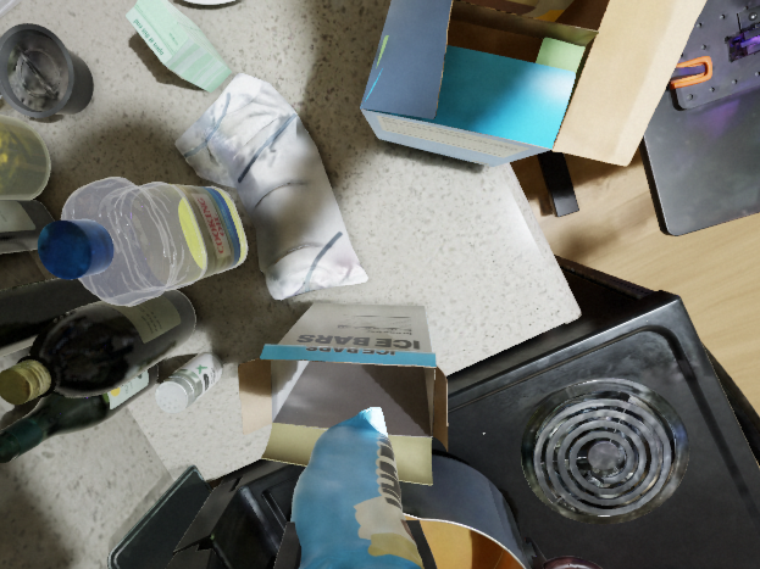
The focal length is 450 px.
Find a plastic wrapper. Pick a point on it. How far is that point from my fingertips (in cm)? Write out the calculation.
Where the fingertips would meet: pixel (352, 548), depth ≈ 14.9 cm
Plastic wrapper: pixel (345, 483), depth ≈ 17.0 cm
Ahead = object depth - fingertip depth = 17.0 - 14.9 = 2.1 cm
Right of the fingertips ≈ -0.2 cm
Down from the fingertips ≈ -1.3 cm
Total distance = sqrt(ahead^2 + right^2 + down^2) = sqrt(2.1^2 + (-0.2)^2 + (-1.3)^2) = 2.5 cm
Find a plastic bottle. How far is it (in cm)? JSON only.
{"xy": [157, 228], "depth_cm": 37.1}
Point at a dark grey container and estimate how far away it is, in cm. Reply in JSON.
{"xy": [29, 66], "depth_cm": 51.6}
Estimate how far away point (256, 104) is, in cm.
53.3
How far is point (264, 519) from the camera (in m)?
0.59
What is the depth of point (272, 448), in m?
0.37
